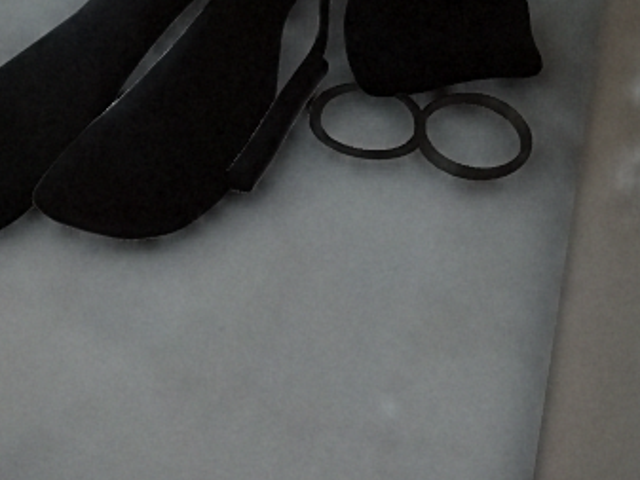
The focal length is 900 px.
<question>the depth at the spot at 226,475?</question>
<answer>Approx. 0.143 m.</answer>
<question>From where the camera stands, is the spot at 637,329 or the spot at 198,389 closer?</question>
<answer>The spot at 637,329.</answer>
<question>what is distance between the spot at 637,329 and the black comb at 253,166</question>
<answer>Approx. 0.091 m.</answer>
